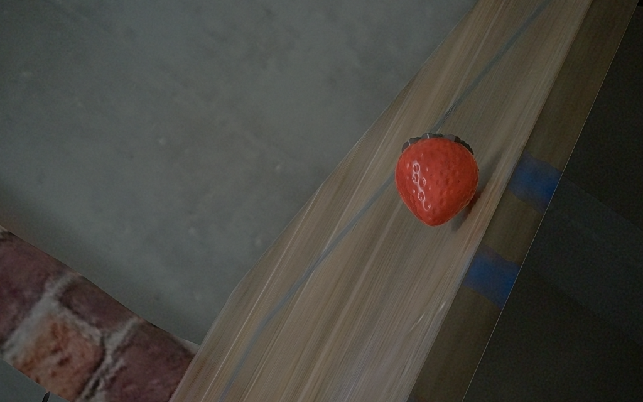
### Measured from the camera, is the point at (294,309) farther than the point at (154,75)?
No.

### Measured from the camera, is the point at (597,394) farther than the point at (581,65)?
Yes.

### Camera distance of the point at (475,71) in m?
Roughly 1.42 m.

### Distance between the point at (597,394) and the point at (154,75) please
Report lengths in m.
Best guess: 0.45 m.

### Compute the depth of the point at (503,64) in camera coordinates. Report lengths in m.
It's 1.33 m away.

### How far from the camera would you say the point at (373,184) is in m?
Around 1.52 m.

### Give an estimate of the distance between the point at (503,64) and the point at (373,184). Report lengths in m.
About 0.22 m apart.

